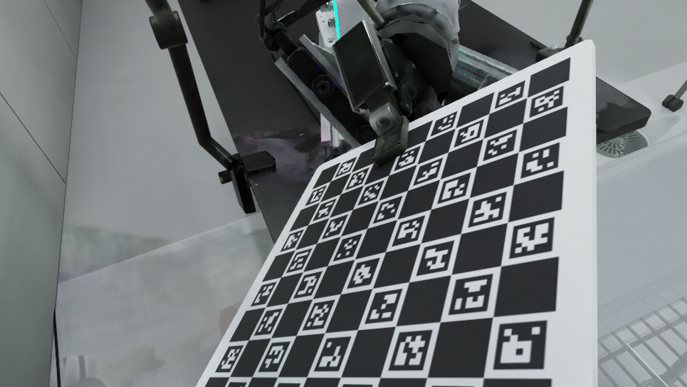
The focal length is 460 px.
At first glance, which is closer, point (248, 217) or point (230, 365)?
point (230, 365)

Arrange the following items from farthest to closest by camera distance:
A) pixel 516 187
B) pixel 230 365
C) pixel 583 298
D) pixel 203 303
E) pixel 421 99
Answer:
pixel 203 303, pixel 421 99, pixel 230 365, pixel 516 187, pixel 583 298

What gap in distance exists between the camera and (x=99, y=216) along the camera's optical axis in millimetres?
1719

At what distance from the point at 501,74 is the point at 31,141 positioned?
1.69 meters

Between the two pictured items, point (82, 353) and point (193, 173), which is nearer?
point (82, 353)

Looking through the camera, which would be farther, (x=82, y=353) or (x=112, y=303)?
(x=112, y=303)

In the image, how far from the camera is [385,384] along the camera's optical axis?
0.15m

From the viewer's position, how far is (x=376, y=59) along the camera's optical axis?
29.6 centimetres

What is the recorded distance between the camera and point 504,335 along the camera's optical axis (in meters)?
0.14

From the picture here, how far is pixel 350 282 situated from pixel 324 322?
22mm

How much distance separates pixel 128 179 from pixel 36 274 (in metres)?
0.55

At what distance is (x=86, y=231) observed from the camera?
167.0 centimetres

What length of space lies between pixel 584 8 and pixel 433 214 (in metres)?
0.72

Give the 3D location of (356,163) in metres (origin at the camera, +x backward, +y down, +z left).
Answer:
(-0.304, -0.020, -0.009)

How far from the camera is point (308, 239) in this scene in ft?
0.90

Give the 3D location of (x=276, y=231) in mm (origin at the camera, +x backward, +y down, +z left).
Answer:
(-588, 50, 86)

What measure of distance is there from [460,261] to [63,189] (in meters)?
2.02

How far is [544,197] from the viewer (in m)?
0.16

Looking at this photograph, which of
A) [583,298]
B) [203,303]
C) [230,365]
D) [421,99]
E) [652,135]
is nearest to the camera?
[583,298]

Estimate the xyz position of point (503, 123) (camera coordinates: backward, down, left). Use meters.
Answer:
(-0.217, -0.033, -0.076)

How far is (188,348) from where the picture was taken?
1308 millimetres

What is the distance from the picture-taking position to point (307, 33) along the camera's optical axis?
97.6 centimetres

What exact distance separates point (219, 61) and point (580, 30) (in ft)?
2.19
